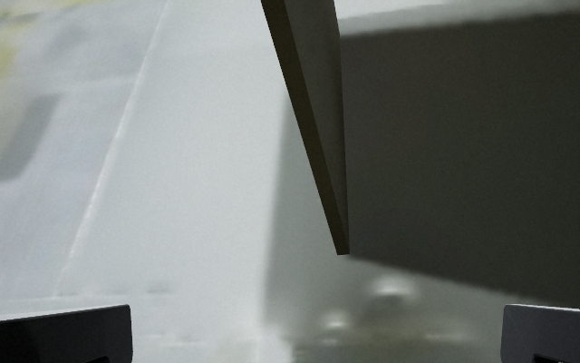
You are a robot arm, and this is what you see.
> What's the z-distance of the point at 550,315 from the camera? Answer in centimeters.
9.6 centimetres
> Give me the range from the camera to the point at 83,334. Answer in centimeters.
9.1 centimetres
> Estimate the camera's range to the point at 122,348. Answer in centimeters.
11.1 centimetres
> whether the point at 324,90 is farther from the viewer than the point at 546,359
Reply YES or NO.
YES
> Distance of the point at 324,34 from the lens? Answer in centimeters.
68.0 centimetres
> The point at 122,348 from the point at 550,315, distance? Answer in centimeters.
9.1 centimetres
